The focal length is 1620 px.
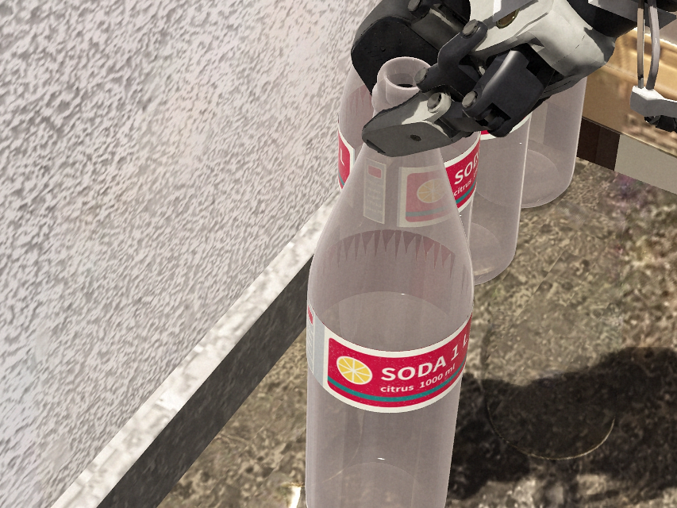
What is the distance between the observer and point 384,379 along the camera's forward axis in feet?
2.605

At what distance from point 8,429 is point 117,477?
10.6cm

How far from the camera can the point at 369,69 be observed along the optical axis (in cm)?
72.5

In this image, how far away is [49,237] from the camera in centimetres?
79.0

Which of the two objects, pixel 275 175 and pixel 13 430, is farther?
pixel 275 175

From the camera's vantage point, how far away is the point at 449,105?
0.674 metres

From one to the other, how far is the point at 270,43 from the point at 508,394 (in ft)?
0.926

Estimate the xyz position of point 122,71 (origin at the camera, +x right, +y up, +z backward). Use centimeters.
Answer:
(-10.6, 8.9, -79.1)

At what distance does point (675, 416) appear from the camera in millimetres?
1024

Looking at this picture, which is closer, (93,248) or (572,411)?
(93,248)

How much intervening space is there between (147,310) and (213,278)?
70 millimetres

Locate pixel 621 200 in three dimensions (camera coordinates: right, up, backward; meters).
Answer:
(0.204, 0.039, -1.165)

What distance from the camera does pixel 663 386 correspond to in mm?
1042

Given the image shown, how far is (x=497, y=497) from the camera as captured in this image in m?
0.979

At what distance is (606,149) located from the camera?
136.9 centimetres

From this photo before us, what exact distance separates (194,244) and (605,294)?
12.42 inches

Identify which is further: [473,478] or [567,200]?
[567,200]
